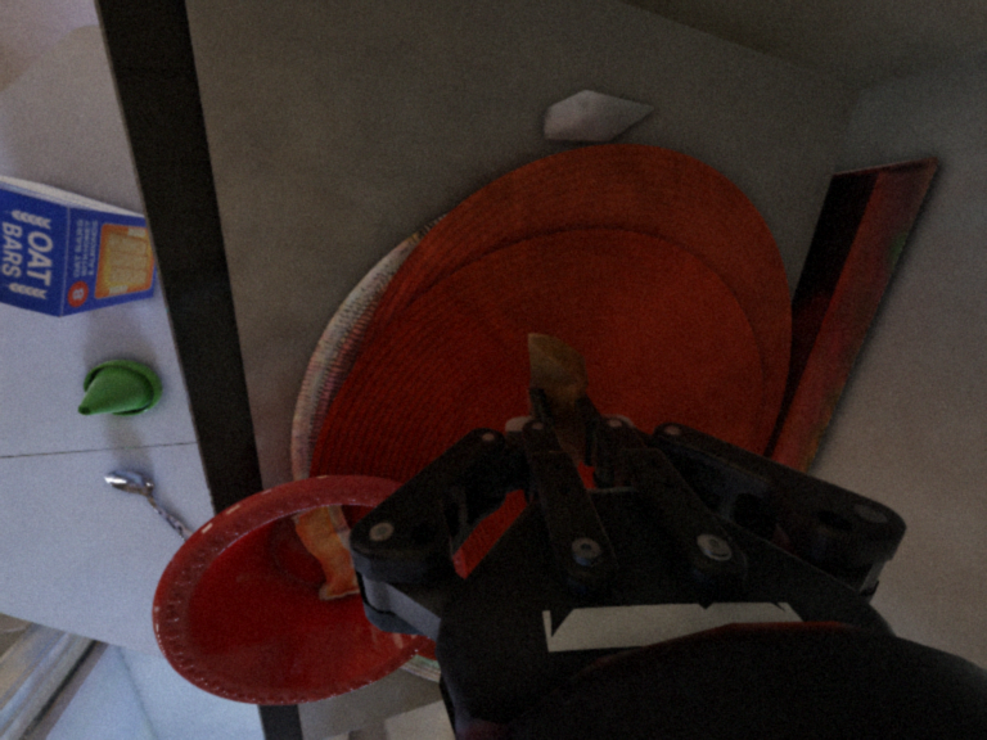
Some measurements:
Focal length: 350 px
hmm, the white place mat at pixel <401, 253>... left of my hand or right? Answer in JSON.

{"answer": "left"}

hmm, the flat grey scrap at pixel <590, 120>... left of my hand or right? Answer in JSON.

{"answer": "right"}

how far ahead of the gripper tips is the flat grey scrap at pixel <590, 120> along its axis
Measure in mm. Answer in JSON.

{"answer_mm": 90}

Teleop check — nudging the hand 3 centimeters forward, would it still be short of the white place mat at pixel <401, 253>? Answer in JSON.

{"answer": true}

